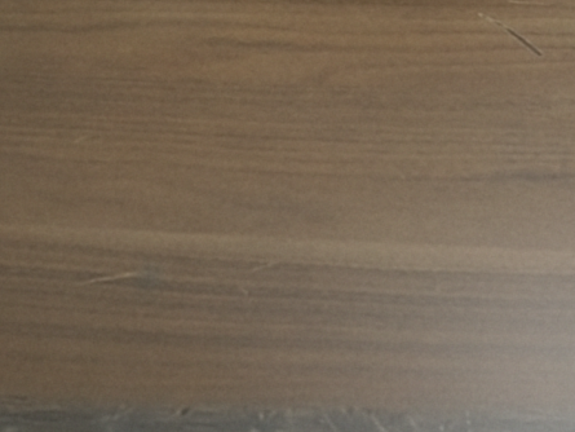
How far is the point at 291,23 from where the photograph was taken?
711 mm

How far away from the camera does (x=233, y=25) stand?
711 mm

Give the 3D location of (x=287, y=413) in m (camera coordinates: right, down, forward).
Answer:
(0.000, 0.083, 0.626)

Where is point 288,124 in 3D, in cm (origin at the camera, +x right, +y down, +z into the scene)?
(0.1, -4.3, 68.6)

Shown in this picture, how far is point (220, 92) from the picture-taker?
0.695 meters

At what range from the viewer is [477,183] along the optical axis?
670 mm

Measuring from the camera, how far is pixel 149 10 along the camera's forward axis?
2.348ft

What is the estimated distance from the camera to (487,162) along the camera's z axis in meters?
0.675

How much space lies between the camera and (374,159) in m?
0.677

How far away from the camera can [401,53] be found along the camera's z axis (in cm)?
70.2

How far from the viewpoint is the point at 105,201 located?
671 millimetres
